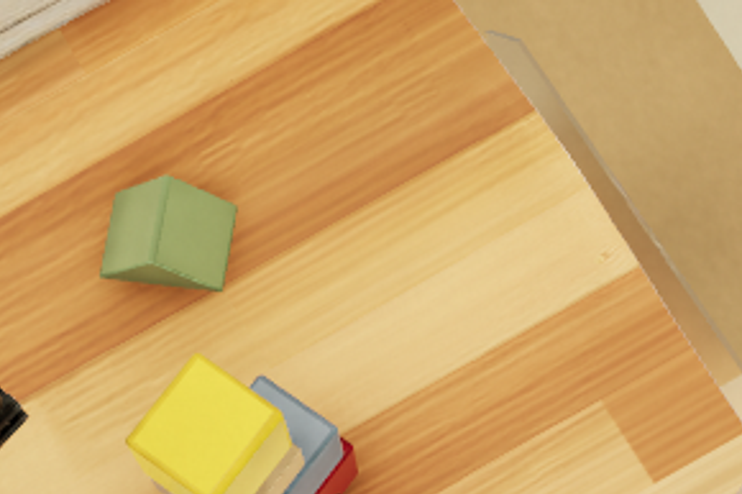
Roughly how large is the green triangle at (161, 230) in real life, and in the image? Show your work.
Real size ≈ 3.9 cm
Edges: (110, 222), (232, 242)
Apparent size = sqrt((232 - 110)^2 + (242 - 222)^2) = 124 px
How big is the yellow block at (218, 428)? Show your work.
Real size ≈ 3.4 cm
Edges: (171, 492), (248, 389)
Apparent size = sqrt((248 - 171)^2 + (492 - 389)^2) = 129 px
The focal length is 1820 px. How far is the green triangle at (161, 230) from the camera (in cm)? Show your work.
Depth = focal length * real size / apparent size = 1820 * 3.9 / 124 = 57.2 cm
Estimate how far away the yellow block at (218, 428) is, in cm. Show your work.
Depth = focal length * real size / apparent size = 1820 * 3.4 / 129 = 48.0 cm
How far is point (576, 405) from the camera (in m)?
0.544
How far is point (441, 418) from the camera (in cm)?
54.8
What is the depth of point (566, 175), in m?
0.561
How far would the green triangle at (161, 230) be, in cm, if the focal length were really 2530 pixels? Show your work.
Depth = focal length * real size / apparent size = 2530 * 3.9 / 124 = 79.6 cm
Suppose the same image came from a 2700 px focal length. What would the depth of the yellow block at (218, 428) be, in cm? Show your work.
Depth = focal length * real size / apparent size = 2700 * 3.4 / 129 = 71.2 cm
